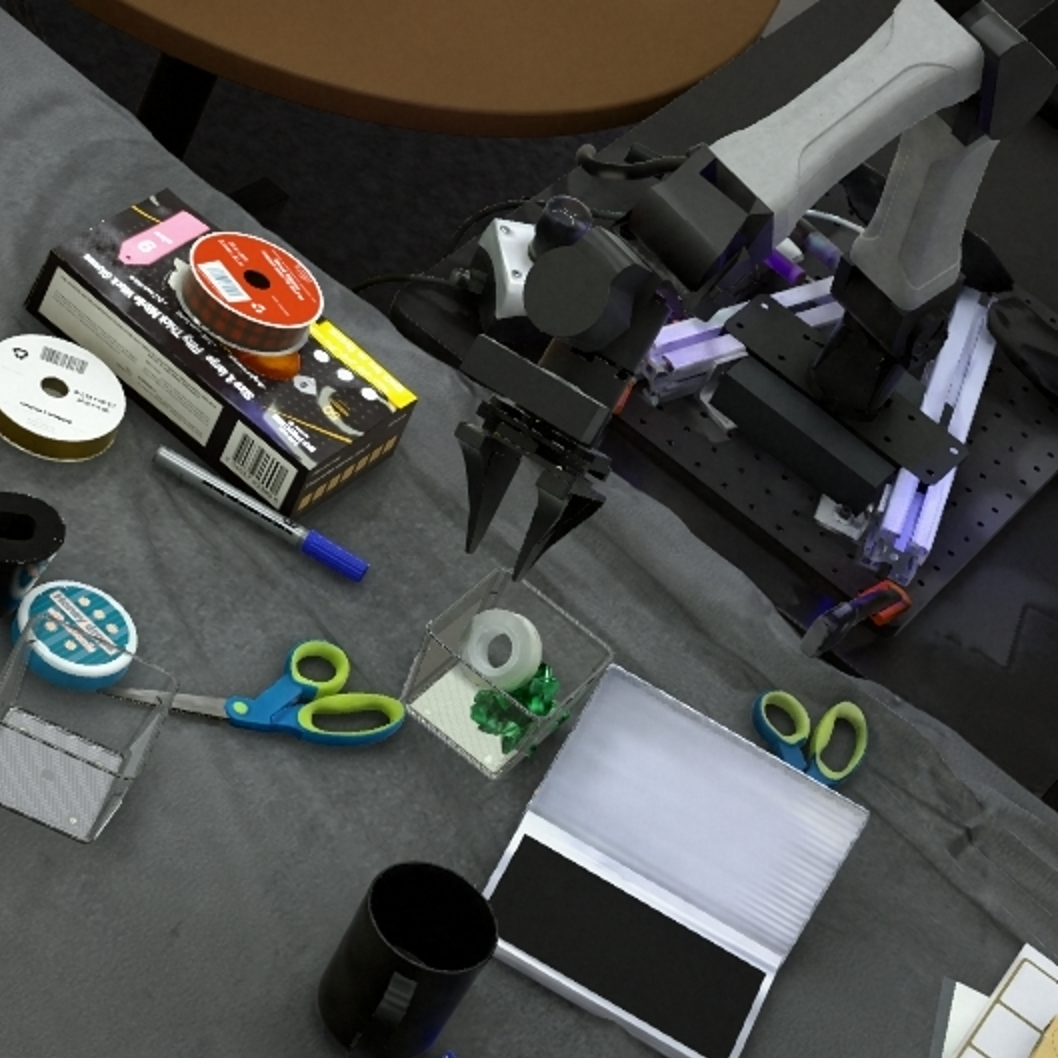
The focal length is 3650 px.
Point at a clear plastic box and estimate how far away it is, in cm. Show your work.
Position in the image: (447, 709)
Edge pixels: (442, 741), (553, 602)
Size in pixels = sqrt((553 - 442)^2 + (741 - 602)^2) = 178 px
Real size: about 11.9 cm
Depth = focal length * real size / size in pixels = 3650 * 11.9 / 178 = 244.0 cm
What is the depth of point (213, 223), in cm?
266.9
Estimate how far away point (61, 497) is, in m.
2.422
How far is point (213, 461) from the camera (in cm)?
248.9
